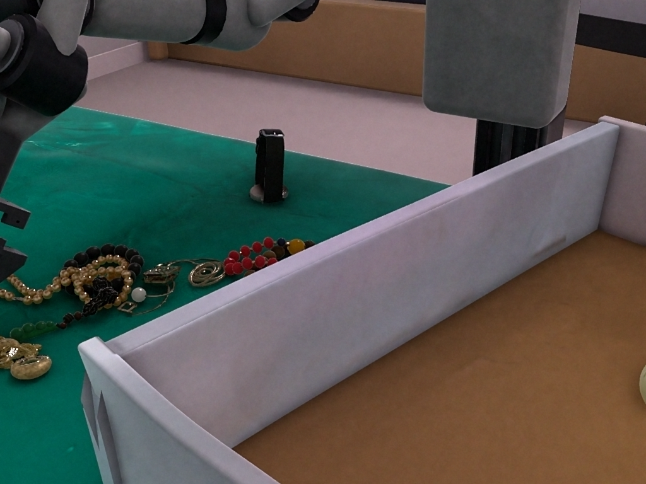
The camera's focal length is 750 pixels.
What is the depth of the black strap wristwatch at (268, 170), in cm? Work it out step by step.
True span: about 7.3 cm
Endpoints: (268, 128), (268, 202)
Span in the image = 202 - 128 = 74 px
Depth = focal length * true span / span in the image = 750 * 7.3 / 74 = 74.0 cm
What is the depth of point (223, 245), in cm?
67.8
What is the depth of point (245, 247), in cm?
64.7
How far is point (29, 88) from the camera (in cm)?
50.5
